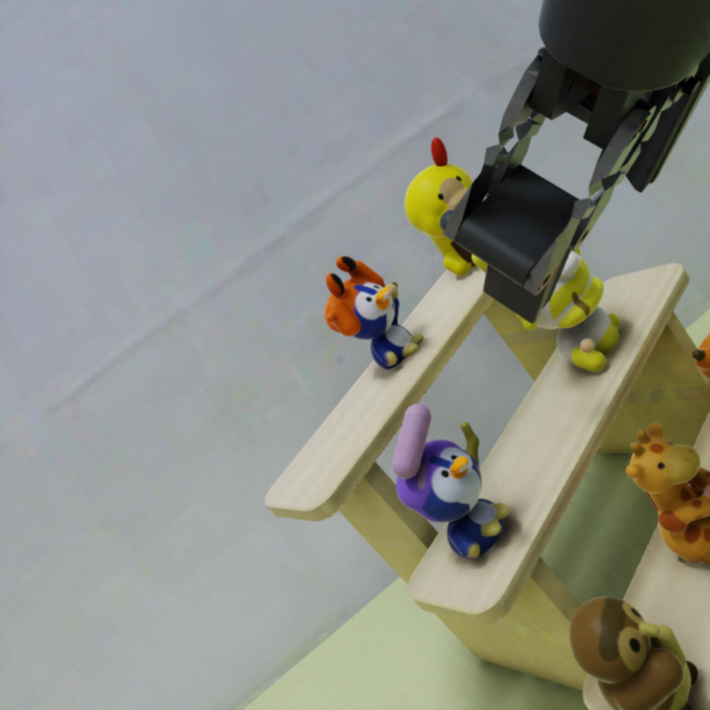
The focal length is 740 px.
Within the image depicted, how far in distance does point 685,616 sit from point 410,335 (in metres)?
0.160

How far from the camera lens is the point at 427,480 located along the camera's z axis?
269mm

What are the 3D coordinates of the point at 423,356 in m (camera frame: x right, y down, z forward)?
(0.031, 0.001, 0.329)

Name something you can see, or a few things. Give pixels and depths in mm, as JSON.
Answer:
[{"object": "brown owl figurine", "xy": [599, 639], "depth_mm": 229}, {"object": "spotted animal figurine", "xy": [672, 474], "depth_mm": 261}, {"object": "purple hooded animal figurine", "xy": [429, 470], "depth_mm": 271}]

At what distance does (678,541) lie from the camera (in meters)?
0.275

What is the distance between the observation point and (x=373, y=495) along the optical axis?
0.306m

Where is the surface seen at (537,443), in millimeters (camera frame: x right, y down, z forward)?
(78, 38, 314)

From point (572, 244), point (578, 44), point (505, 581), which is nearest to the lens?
point (578, 44)

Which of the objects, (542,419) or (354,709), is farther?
(354,709)

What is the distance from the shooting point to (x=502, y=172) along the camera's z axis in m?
0.219

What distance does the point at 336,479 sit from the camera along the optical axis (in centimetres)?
29.1

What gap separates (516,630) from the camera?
12.56 inches

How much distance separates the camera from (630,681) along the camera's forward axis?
0.756 ft

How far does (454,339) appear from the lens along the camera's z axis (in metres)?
0.330

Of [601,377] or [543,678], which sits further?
[543,678]

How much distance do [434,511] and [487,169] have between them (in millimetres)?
126

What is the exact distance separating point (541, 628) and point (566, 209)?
6.99 inches

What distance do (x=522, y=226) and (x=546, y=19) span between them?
0.184 feet
